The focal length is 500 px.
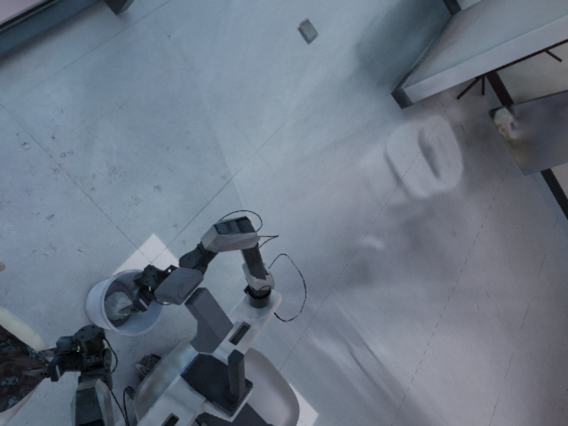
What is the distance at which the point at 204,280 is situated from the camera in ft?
7.23

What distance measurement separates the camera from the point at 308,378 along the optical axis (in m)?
2.46

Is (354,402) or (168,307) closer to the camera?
(168,307)

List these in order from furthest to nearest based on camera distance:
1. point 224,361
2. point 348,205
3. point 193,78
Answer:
1. point 348,205
2. point 193,78
3. point 224,361

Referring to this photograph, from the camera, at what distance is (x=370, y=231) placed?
2932 millimetres

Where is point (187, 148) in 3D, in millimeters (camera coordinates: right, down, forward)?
(-434, -290, 2270)

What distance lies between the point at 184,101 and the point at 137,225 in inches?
24.79

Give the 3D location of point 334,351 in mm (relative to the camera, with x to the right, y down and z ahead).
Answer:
(259, 717, 2595)

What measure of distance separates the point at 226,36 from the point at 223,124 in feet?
1.55

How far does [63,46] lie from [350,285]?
5.884 ft

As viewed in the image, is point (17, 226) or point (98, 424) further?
point (17, 226)

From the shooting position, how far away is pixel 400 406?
2830 millimetres

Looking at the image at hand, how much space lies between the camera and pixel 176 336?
6.817 ft

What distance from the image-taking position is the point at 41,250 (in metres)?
1.82

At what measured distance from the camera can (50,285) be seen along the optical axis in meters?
1.82

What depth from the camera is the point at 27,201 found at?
71.63 inches

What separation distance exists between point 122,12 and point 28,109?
63.0 cm

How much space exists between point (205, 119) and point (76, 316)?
1.04 metres

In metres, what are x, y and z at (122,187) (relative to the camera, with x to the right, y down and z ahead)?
(-0.659, -0.103, 2.047)

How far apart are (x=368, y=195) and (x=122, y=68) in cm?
153.9

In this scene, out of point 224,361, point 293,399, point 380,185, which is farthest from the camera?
point 380,185

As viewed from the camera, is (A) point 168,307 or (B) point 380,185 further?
(B) point 380,185

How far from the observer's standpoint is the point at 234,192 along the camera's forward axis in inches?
93.98
